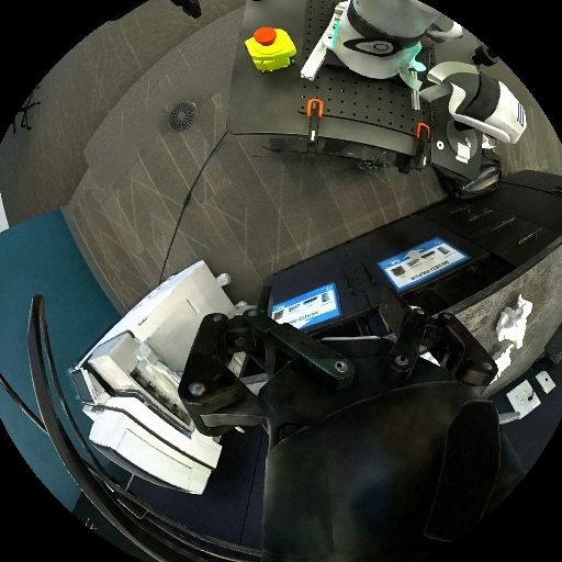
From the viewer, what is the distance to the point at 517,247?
37.4 centimetres

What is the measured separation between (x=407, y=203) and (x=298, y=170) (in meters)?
0.652

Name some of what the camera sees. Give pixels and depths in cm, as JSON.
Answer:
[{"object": "mixed paper cabinet door", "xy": [409, 245], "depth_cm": 76.1}, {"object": "drawer", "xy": [446, 212], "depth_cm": 82.5}, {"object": "white crumpled paper", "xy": [512, 330], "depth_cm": 29.6}]

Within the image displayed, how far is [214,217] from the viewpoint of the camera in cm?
122.4

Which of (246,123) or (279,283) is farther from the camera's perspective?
(279,283)

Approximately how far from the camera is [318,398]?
0.066m

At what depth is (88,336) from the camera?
123.4 centimetres

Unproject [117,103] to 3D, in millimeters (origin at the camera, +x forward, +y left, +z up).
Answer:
(863, 1200, 1305)

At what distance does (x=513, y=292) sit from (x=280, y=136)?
119.0 centimetres

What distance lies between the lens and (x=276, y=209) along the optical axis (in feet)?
3.805

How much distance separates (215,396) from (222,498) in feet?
4.238

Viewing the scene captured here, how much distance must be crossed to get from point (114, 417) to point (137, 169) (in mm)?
1446

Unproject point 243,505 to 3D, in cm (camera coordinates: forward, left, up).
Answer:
(62.4, 18.4, -109.0)

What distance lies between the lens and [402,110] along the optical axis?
11.39 inches

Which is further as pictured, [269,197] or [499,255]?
[269,197]

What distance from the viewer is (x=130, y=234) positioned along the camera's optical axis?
134.3cm

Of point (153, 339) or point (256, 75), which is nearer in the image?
point (256, 75)

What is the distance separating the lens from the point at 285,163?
1.034 m
